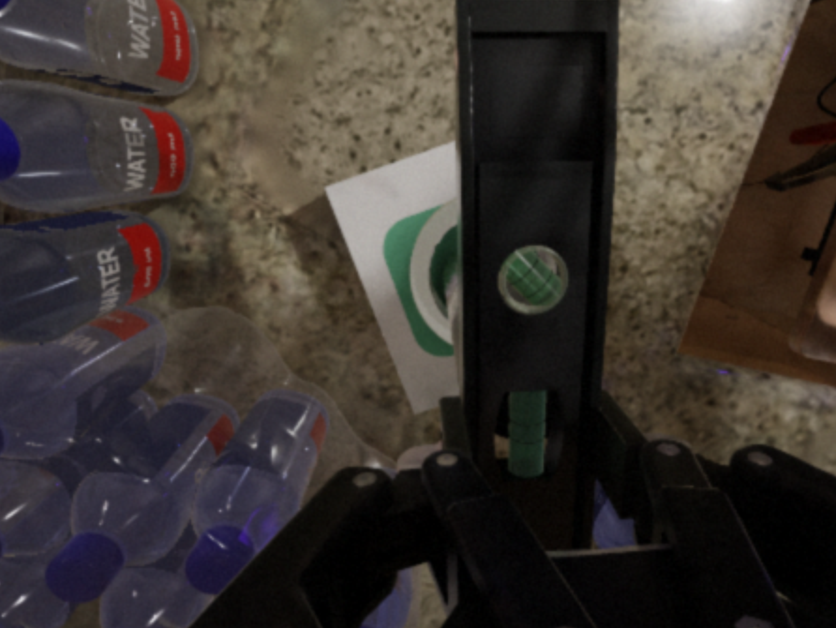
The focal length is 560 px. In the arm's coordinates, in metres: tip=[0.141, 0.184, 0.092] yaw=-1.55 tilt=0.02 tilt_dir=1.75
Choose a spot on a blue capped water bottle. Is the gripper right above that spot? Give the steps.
Blue capped water bottle: at (72, 164)
Where the gripper would land: (510, 388)
Error right in the picture ≈ -0.195 m
Error up in the picture ≈ 0.080 m
Picture right, in the arm's axes = (cos(yaw), sin(yaw)) = (cos(-1.55), sin(-1.55)) = (0.021, -1.000)
Picture up, in the arm's axes = (-sin(yaw), cos(yaw)) = (1.000, 0.021)
Move = error right × picture right + error up × picture up = -0.195 × (0.021, -1.000) + 0.080 × (1.000, 0.021) = (0.076, 0.197) m
New position = tip + move = (0.141, 0.184) + (0.076, 0.197) = (0.217, 0.381) m
Length of the move = √(0.076² + 0.197²) = 0.211 m
Lined up (within 0.02 m)? 0.211 ≥ 0.02, so no
